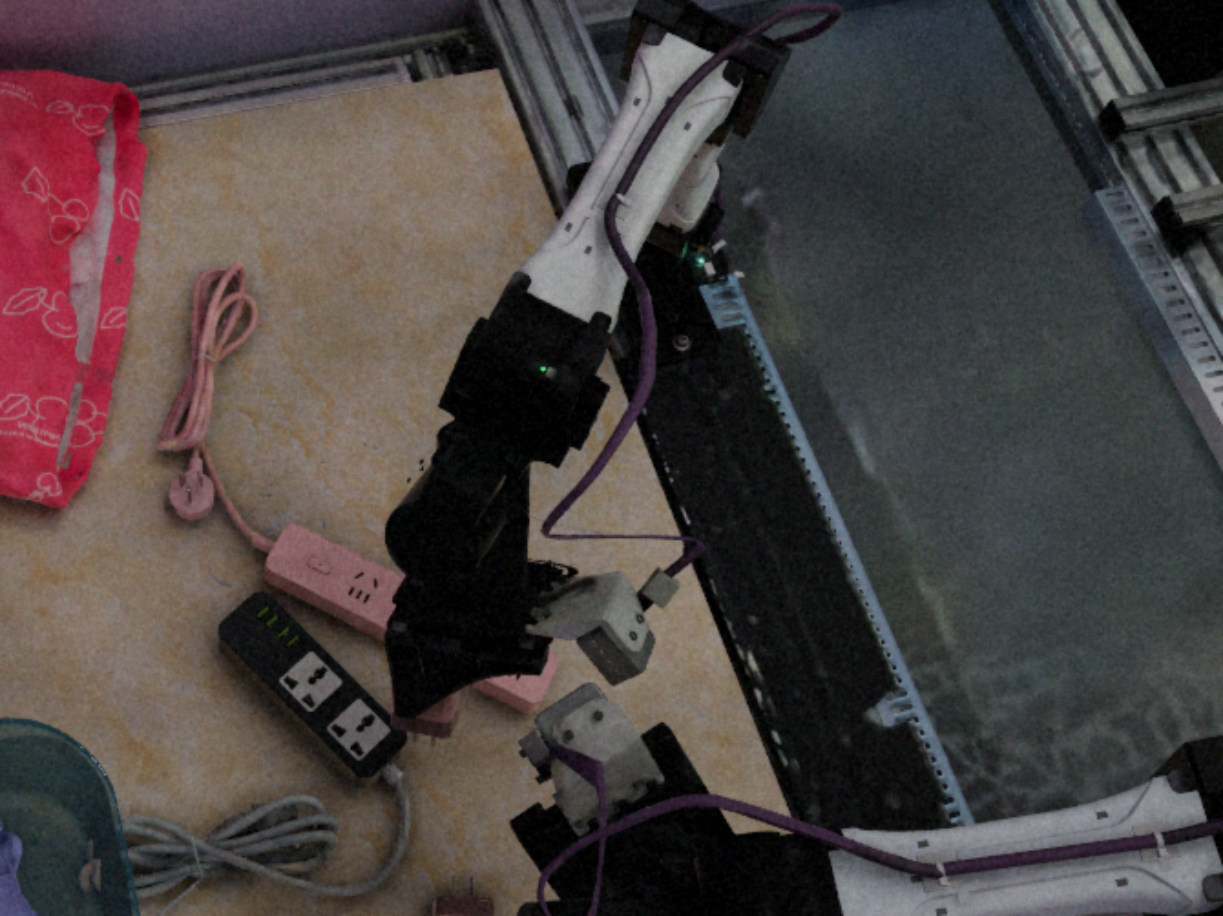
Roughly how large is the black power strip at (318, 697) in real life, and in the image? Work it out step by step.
Physical size ≈ 17.2 cm
Edge pixels: (232, 611), (399, 778)
Size in the image = sqrt((399 - 232)^2 + (778 - 611)^2) = 236 px
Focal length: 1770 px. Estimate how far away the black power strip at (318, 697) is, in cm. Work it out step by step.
Distance from the camera = focal length * physical size / size in the image = 1770 * 17.2 / 236 = 129.0 cm
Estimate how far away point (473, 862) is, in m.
1.28
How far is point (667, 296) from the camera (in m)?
1.47
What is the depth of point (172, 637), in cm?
132.4
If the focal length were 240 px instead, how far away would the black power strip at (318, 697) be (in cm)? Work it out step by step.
Distance from the camera = focal length * physical size / size in the image = 240 * 17.2 / 236 = 17.5 cm
